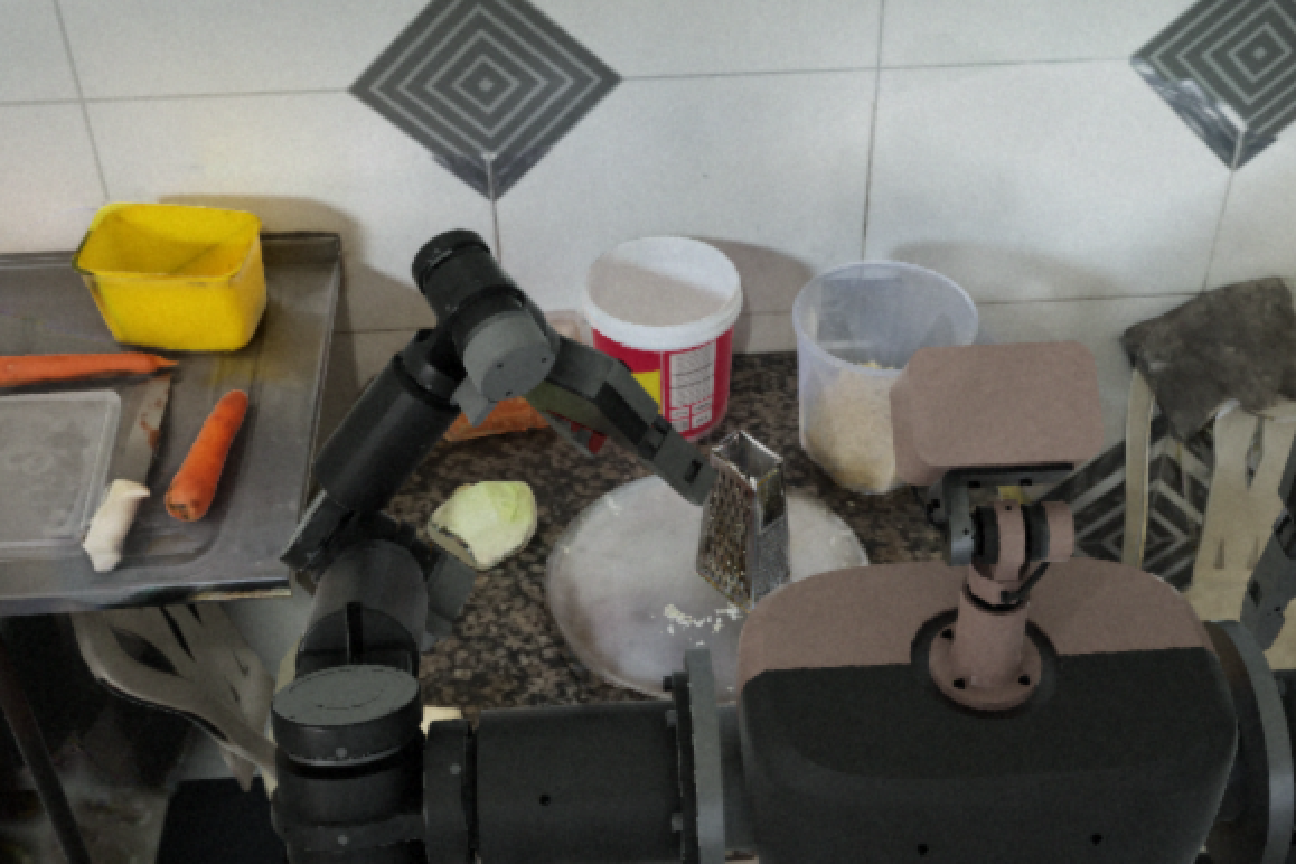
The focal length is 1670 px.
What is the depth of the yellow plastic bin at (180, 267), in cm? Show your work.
Actual size ≈ 19.6 cm
Edge pixels: (76, 271), (263, 281)
Apparent size = √((263 − 76)² + (281 − 271)²) = 187 px
Distance from the camera = focal length × actual size / apparent size = 1670 × 19.6 / 187 = 175.0 cm
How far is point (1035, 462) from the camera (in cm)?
93.6
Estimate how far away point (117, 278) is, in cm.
177.2
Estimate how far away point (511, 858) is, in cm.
102.7
